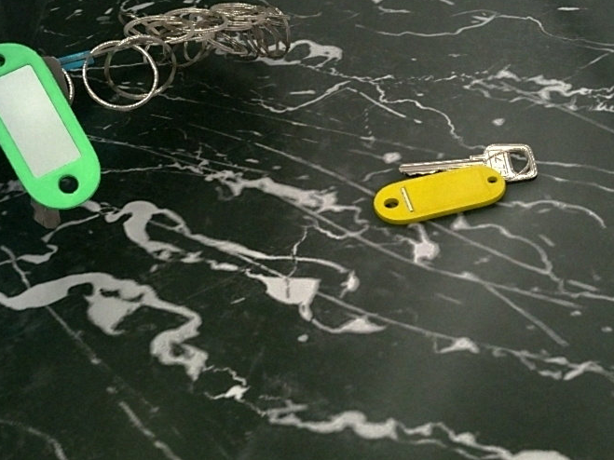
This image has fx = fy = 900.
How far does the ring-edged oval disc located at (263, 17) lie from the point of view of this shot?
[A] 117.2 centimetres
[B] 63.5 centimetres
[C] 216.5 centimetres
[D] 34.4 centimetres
[D]

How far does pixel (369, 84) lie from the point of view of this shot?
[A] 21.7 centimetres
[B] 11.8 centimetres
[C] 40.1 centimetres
[C]

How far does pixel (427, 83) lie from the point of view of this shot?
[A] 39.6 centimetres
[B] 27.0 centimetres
[A]

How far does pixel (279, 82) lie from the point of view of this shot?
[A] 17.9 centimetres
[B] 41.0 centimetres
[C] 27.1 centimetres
[B]

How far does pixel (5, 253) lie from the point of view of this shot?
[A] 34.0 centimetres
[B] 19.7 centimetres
[A]

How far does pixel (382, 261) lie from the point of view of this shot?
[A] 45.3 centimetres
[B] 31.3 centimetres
[B]

